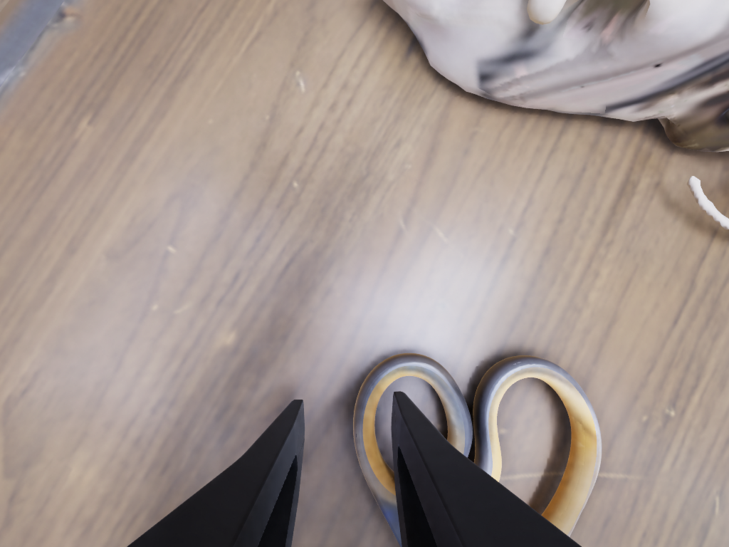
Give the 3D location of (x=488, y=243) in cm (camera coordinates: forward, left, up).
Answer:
(14.3, -4.9, 1.2)

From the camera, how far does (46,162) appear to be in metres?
0.14

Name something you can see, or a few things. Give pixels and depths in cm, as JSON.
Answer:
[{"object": "scissors", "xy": [582, 459], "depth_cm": 12.1}]

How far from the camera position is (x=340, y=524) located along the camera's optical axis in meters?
0.13

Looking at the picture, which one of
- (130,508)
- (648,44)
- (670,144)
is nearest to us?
(648,44)

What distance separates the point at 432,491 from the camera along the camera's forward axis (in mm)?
61

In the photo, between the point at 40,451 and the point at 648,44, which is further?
the point at 40,451

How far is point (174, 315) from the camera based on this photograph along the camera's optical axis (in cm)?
13.6

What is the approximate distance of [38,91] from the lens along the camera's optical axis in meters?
0.14

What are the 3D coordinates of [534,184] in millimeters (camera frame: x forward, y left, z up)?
(146, -68, 36)

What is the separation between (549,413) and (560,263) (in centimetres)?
5.7

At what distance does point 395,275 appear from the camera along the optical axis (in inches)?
5.52

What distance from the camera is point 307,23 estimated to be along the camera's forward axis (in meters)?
0.15

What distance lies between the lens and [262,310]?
137mm

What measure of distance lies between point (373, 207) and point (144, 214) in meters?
0.09

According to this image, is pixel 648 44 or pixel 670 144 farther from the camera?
pixel 670 144

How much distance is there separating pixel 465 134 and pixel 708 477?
159 millimetres

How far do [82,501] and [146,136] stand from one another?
0.14 m
